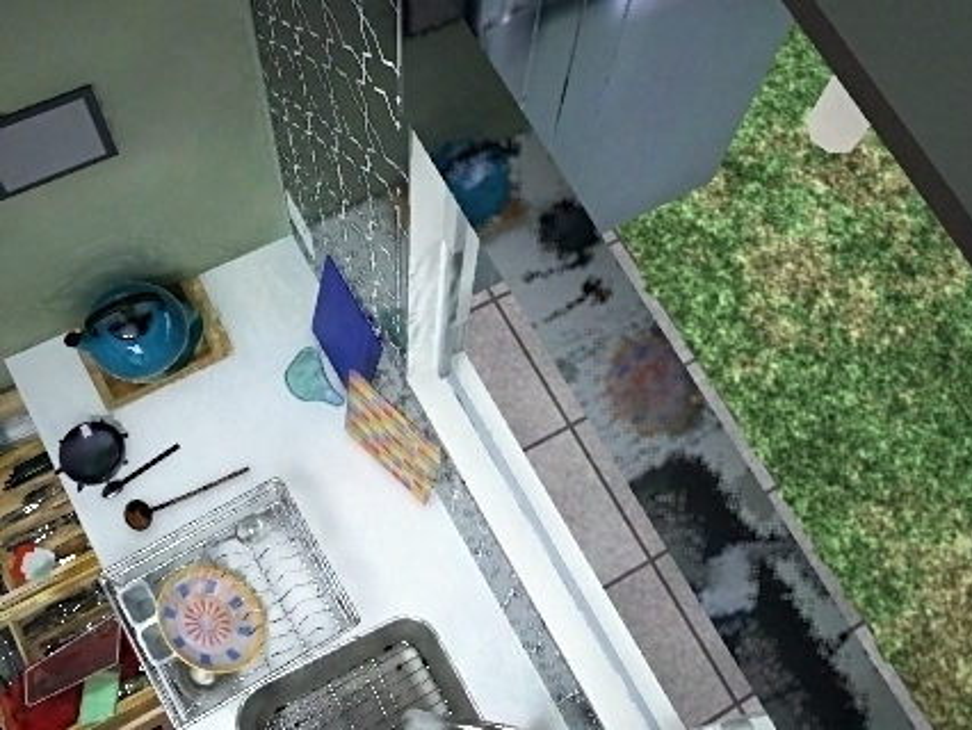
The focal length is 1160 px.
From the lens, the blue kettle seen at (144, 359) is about 2.3 metres away.
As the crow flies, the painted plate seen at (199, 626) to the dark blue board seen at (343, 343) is 0.6 metres.
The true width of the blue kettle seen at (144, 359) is 0.2 metres.
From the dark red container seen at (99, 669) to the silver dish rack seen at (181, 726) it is 0.3 metres.
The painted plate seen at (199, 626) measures 0.2 metres across.
